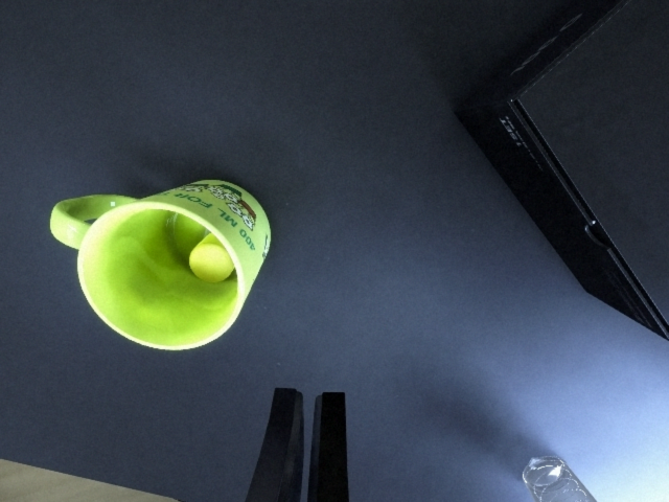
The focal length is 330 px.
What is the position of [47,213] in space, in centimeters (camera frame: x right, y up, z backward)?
(-22.2, 2.9, -25.5)

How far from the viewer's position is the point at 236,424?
0.328 m

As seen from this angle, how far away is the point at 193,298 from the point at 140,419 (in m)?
0.184

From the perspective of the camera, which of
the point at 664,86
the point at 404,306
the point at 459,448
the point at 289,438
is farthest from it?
the point at 459,448

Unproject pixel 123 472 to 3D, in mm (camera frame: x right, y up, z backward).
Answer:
(-221, -232, -345)

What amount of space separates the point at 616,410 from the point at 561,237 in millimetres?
230

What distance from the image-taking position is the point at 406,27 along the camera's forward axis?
0.723 feet

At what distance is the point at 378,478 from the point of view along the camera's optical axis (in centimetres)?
35.8

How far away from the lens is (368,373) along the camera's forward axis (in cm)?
31.2

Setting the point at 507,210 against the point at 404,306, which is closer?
the point at 507,210

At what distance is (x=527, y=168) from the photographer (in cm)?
20.5

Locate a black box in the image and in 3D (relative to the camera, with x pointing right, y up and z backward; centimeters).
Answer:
[606,277], at (18.8, -1.8, -22.7)

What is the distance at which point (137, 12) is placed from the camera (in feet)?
0.701

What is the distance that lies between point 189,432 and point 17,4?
365 mm

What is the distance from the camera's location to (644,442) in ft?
1.152

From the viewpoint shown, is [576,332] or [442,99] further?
[576,332]

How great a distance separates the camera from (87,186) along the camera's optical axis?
9.80 inches

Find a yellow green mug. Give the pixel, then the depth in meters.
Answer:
(159, 275), 0.231 meters

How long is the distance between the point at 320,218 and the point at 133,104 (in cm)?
15.4
